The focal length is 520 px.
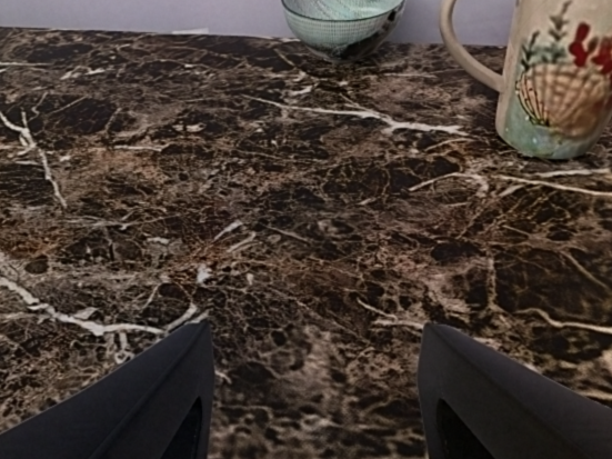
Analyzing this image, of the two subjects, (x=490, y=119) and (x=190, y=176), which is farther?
(x=490, y=119)

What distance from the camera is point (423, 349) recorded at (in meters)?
0.101

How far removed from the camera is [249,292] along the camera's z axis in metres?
0.325

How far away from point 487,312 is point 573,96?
16.1cm

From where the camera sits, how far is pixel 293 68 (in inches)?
20.12

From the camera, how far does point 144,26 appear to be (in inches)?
24.69

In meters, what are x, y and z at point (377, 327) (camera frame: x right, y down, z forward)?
(0.041, 0.056, 0.304)

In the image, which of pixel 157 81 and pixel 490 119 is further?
pixel 157 81

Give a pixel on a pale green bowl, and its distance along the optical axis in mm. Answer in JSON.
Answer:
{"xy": [365, 2], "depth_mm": 531}

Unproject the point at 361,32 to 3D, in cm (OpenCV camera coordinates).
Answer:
(4.8, -17.1, 45.5)

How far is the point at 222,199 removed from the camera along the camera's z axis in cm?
38.5

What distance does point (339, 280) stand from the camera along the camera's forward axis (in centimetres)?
32.8

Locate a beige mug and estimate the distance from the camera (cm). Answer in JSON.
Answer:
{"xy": [601, 46], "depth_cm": 32.3}

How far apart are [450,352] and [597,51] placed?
0.315 m

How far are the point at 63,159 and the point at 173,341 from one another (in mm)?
392

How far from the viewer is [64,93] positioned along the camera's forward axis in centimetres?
49.9

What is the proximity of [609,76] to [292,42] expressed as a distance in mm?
310

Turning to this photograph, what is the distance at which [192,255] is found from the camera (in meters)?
0.349

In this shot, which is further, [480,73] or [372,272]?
[480,73]
